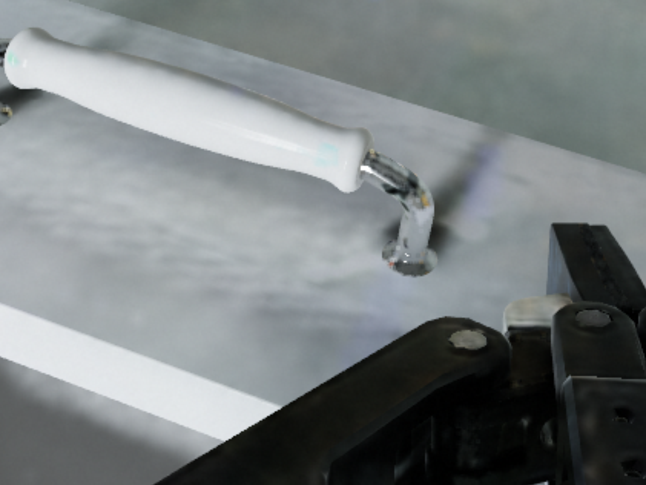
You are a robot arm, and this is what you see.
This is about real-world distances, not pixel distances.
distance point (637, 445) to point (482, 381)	27 mm.
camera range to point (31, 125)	257 mm.
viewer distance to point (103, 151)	251 mm.
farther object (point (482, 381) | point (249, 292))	Point (249, 292).
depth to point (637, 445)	88 mm.
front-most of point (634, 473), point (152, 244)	Point (634, 473).
